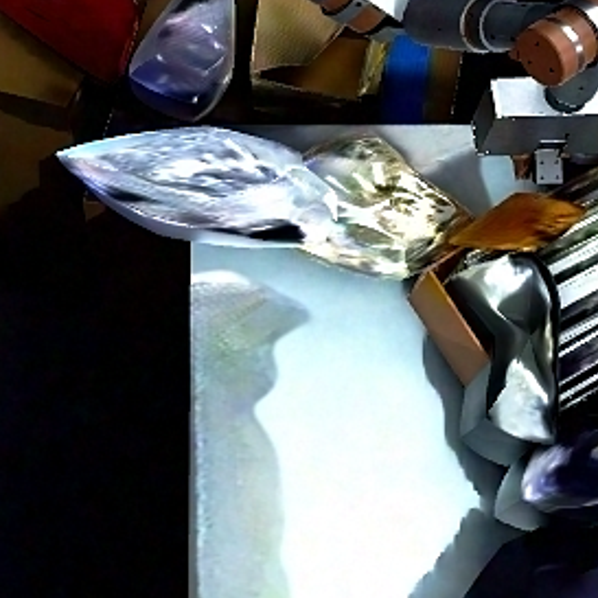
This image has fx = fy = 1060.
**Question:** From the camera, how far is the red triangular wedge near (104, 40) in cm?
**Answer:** 154.0 cm.

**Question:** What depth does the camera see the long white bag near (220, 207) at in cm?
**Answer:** 119.9 cm.

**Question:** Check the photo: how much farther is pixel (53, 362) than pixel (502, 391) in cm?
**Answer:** 87.3 cm.

